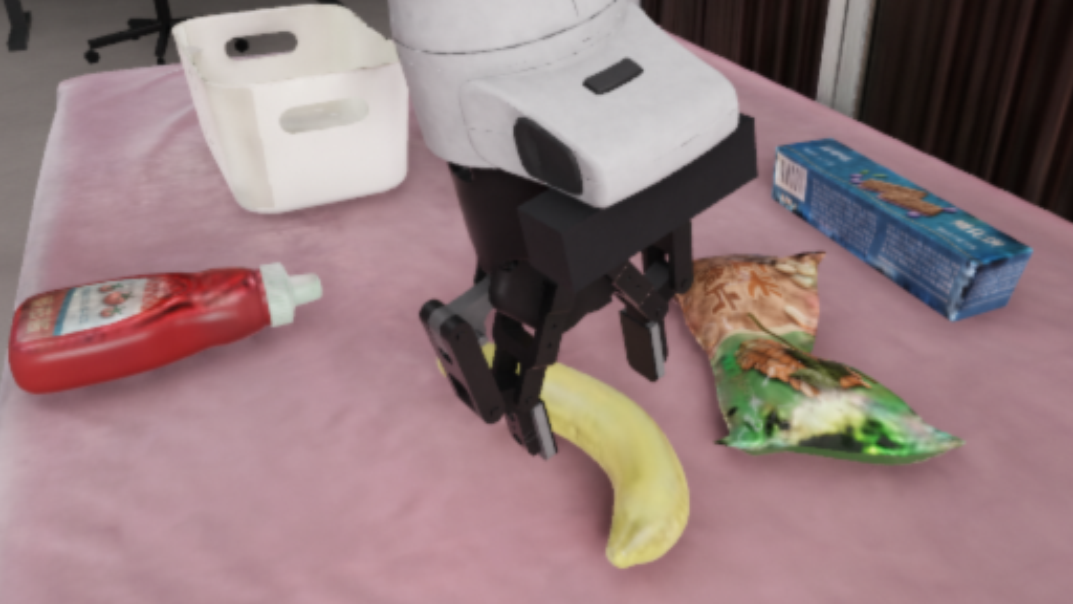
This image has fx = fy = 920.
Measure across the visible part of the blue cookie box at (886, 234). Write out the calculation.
Actual span ≈ 6.8 cm
Endpoints: (869, 265), (914, 184)
Span in the image = √((914 − 869)² + (265 − 184)²) = 93 px
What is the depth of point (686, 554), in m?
0.409
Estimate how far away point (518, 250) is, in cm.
36.4
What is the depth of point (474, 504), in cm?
43.9
